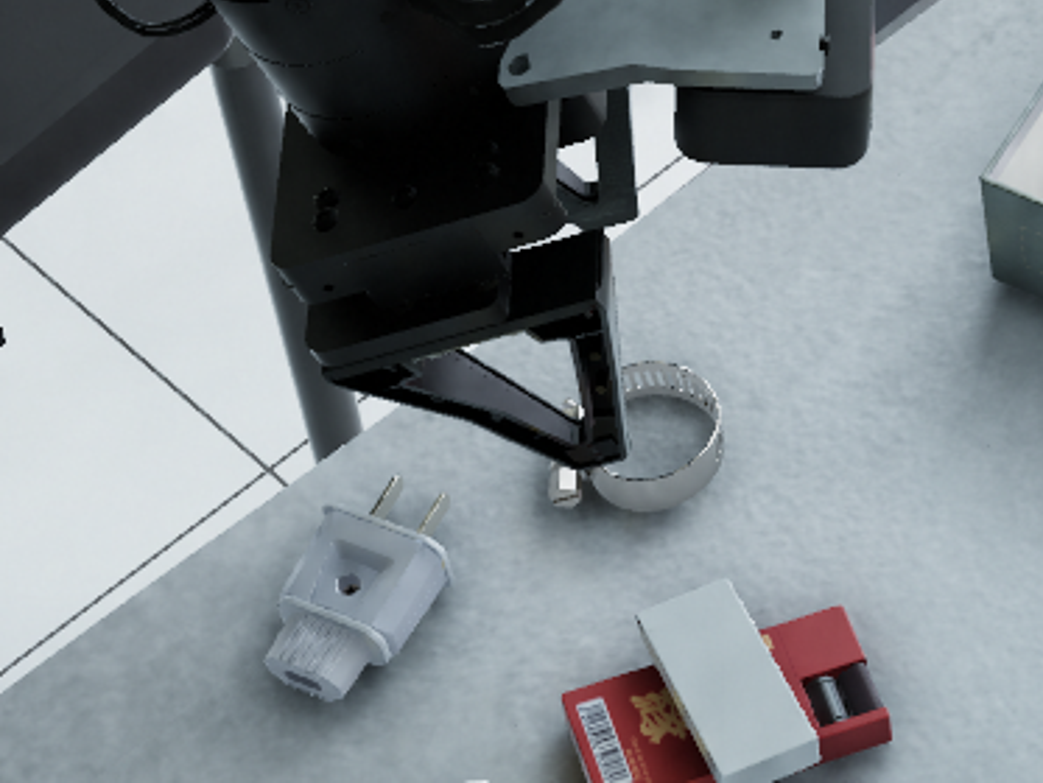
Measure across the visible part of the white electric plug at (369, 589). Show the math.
Real size: about 3.1 cm
Edge pixels: (302, 557), (422, 615)
Size in the image = sqrt((422 - 302)^2 + (615 - 557)^2) = 133 px
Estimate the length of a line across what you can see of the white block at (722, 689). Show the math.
Real size: about 2.5 cm
Edge pixels: (679, 712), (775, 662)
Size in the image = sqrt((775 - 679)^2 + (712 - 662)^2) = 108 px
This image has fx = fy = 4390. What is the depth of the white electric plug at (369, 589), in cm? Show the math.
Depth = focal length * real size / size in the image = 4390 * 3.1 / 133 = 102.3 cm
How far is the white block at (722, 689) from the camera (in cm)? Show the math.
Depth = focal length * real size / size in the image = 4390 * 2.5 / 108 = 101.6 cm
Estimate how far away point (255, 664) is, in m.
1.040
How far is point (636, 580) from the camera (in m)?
1.046
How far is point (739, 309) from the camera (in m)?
1.097
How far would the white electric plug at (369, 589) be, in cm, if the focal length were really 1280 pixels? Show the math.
Depth = focal length * real size / size in the image = 1280 * 3.1 / 133 = 29.8 cm
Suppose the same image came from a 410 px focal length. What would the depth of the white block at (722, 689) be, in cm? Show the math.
Depth = focal length * real size / size in the image = 410 * 2.5 / 108 = 9.5 cm
